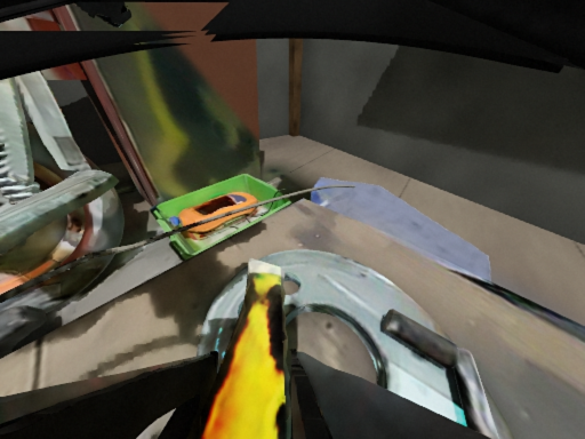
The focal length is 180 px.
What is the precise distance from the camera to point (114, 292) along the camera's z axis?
1.414 feet

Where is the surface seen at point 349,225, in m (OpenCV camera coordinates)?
(0.078, 0.009, 0.247)

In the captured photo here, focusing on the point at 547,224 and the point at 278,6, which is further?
the point at 547,224

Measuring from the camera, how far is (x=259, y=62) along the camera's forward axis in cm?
119.0

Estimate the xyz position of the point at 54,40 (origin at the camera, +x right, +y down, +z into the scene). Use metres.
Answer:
(-0.014, -0.011, 0.011)

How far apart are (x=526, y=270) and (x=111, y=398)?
849 mm

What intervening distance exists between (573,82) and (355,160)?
73.7cm

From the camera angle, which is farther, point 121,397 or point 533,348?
point 533,348

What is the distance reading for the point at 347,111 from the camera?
112.0 cm

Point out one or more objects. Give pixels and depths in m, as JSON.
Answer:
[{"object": "cable", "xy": [55, 272], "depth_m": 0.184}]

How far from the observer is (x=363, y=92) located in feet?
3.277

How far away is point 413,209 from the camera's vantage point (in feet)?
1.696

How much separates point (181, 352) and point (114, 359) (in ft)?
0.149

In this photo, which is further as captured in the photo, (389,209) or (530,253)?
(530,253)

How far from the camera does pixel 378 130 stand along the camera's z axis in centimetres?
100.6

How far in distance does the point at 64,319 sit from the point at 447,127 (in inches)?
53.46

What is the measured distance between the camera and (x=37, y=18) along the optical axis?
1.120 feet

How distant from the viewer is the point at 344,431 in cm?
1.9
